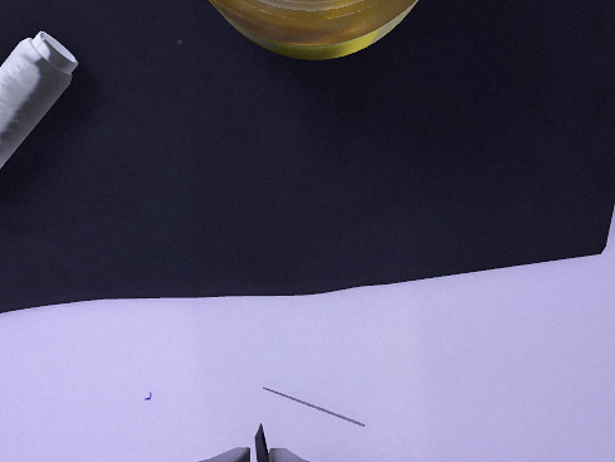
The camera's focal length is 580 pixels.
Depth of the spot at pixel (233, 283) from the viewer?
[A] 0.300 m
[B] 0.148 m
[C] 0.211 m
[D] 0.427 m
[C]
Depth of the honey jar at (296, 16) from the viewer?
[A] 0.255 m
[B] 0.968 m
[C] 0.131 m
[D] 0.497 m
[C]
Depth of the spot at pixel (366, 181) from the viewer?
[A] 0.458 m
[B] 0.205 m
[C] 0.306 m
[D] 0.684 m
[B]
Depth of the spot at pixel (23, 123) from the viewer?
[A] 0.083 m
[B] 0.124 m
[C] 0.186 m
[C]
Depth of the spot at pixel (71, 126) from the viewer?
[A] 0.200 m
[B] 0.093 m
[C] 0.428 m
[A]
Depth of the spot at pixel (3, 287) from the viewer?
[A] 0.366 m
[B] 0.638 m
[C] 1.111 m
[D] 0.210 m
[D]
